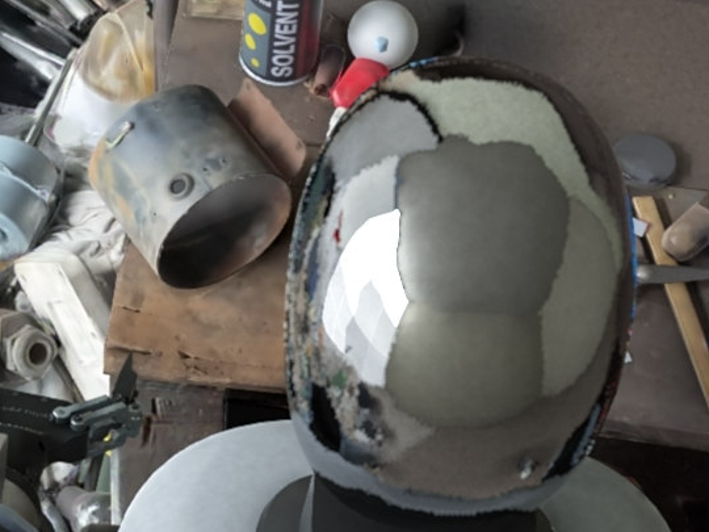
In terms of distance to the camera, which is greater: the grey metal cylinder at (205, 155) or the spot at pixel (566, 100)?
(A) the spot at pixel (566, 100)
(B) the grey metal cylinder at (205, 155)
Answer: B
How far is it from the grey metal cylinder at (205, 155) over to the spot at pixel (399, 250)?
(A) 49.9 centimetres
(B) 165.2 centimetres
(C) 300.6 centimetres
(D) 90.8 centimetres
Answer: D
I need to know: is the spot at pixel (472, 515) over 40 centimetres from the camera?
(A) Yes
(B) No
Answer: A
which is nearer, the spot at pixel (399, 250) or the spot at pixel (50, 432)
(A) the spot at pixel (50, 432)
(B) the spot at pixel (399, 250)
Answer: B
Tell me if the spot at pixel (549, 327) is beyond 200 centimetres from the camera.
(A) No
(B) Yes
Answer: A
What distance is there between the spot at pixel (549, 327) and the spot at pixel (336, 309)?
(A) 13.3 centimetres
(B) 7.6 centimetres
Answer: B
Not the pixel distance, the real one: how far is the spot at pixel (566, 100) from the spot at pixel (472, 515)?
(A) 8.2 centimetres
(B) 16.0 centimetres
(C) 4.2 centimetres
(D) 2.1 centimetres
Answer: B
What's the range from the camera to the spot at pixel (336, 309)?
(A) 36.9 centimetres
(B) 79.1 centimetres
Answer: B
